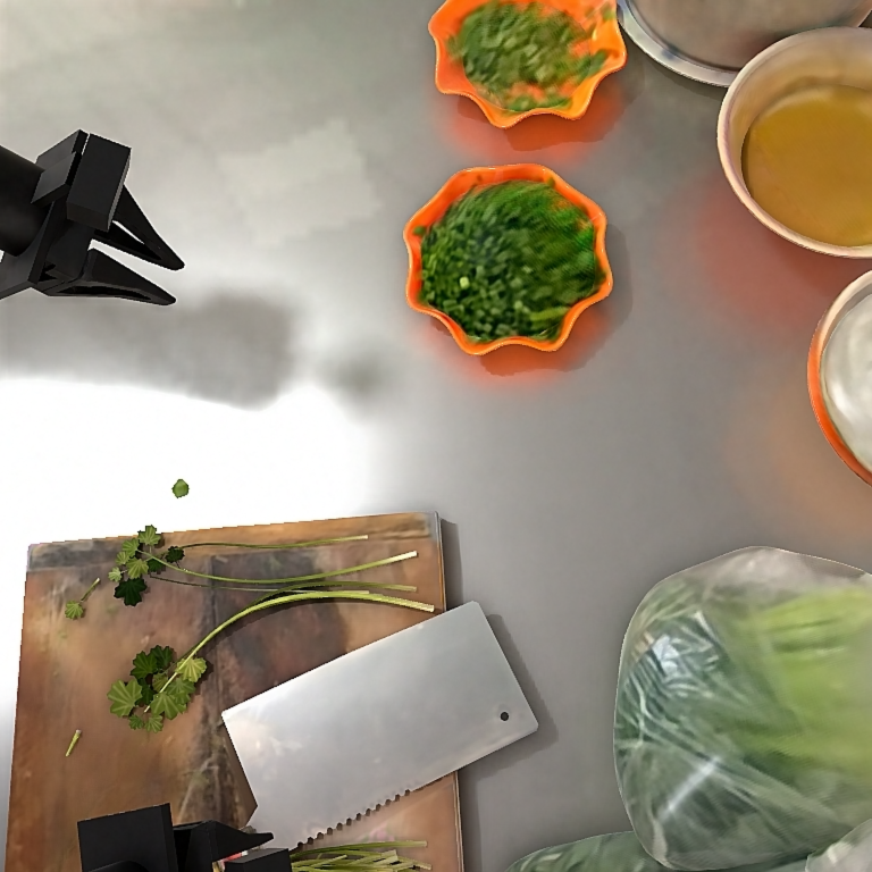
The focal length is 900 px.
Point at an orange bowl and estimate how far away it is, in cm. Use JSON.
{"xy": [458, 183], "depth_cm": 71.4}
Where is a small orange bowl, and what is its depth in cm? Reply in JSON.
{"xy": [602, 22], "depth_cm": 74.8}
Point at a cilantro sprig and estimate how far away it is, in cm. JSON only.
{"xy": [145, 662], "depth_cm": 62.7}
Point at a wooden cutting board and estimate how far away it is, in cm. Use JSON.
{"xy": [52, 789], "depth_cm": 61.5}
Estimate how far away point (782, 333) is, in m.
0.693
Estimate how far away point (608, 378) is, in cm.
69.3
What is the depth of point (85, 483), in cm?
70.1
